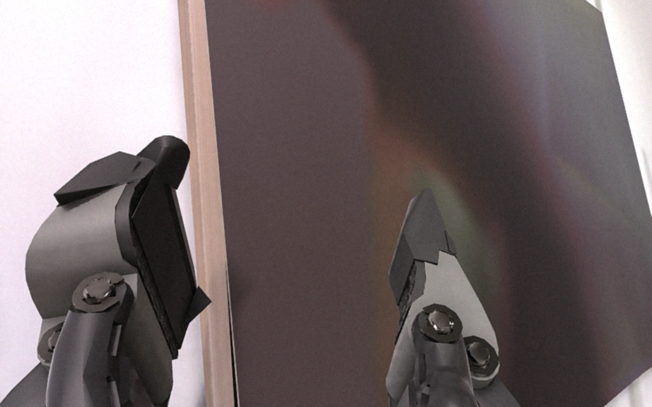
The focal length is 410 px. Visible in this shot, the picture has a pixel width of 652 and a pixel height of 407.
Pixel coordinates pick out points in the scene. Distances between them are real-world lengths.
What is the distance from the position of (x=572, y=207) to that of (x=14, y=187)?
36.0 centimetres

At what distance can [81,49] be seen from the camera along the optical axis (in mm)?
163

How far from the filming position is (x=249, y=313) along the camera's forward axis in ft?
0.471

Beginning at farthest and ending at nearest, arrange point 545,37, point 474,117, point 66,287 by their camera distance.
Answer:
1. point 545,37
2. point 474,117
3. point 66,287

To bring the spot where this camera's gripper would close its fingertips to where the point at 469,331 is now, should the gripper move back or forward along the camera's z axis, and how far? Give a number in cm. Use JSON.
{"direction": "back", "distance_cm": 4.1}

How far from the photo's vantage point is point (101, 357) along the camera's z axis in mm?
66

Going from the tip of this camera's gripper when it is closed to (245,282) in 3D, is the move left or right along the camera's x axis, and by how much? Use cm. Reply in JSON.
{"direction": "left", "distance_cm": 2.1}

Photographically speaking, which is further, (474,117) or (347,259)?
(474,117)

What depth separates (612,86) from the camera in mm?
462

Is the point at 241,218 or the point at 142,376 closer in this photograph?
the point at 142,376

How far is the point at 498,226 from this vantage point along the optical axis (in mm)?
256

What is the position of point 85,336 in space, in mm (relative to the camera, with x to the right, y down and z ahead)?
(-39, 22, 66)

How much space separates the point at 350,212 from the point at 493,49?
0.651 feet

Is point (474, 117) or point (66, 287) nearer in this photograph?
point (66, 287)

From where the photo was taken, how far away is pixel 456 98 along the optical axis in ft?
0.834

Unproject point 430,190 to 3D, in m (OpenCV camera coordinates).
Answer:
(0.032, -0.004, 0.124)

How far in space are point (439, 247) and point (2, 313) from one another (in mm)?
140

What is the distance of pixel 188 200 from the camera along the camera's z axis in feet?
0.584

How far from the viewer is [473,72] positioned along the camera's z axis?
10.76 inches

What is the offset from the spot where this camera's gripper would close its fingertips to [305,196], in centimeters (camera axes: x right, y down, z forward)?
(-0.1, -0.1, 3.6)

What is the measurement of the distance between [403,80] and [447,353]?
178mm

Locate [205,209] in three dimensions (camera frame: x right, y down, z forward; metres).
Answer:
(-0.048, 0.002, 0.162)

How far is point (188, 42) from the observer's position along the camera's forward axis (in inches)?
7.30

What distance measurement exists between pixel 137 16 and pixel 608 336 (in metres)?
0.388

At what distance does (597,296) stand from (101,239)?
14.38 inches

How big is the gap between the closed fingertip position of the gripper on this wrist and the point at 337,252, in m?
0.048

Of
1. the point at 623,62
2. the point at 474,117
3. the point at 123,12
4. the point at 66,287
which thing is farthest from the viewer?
the point at 623,62
